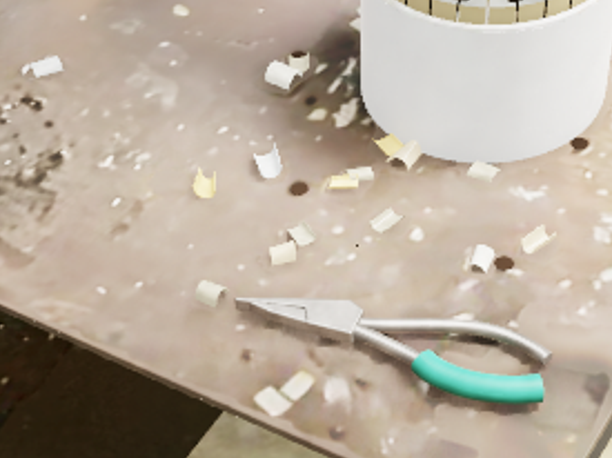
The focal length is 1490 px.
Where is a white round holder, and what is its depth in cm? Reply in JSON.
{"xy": [437, 103], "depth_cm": 75.4}
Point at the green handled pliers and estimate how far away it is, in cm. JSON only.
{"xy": [468, 383], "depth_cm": 67.0}
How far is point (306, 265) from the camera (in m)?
0.742
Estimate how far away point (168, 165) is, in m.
0.798
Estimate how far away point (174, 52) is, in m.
0.858
